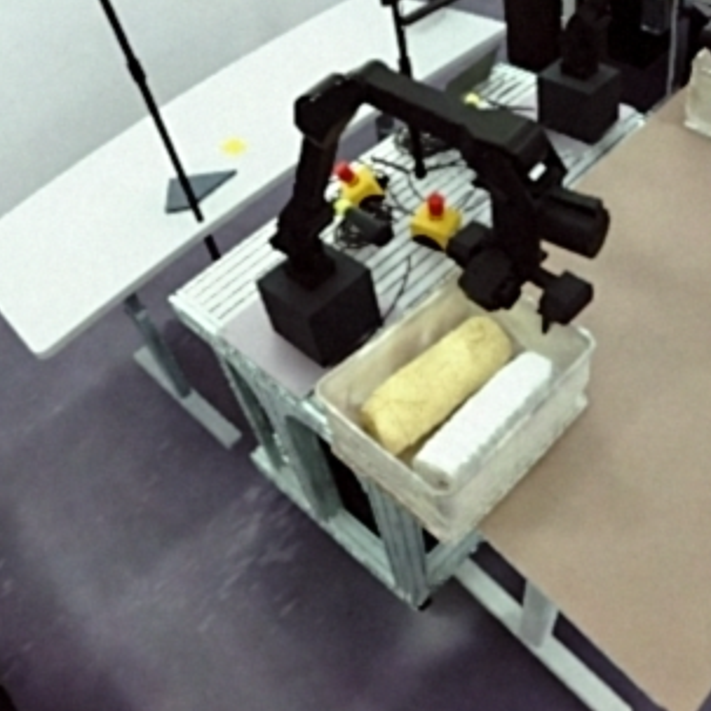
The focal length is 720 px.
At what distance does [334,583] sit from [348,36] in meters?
1.58

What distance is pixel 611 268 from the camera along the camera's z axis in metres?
1.08

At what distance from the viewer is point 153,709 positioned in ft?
5.28

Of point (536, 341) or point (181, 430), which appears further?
point (181, 430)

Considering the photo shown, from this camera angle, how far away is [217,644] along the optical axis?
5.597 ft

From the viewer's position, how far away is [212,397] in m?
2.23

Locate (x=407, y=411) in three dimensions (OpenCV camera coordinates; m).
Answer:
(0.064, 0.069, 0.884)

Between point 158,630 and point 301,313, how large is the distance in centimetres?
109.1

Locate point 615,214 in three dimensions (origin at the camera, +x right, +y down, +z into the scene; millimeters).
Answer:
(442, -240, 1157)

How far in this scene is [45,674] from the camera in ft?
5.58

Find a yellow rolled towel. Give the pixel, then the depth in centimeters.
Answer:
(390,407), 88.0 centimeters

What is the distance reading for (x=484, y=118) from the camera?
0.70m

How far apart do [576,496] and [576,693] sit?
2.884 feet

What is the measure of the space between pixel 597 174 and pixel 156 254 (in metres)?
0.93

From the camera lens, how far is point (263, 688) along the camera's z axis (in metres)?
1.61

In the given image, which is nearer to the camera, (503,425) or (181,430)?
(503,425)

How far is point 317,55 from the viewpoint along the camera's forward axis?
79.40 inches
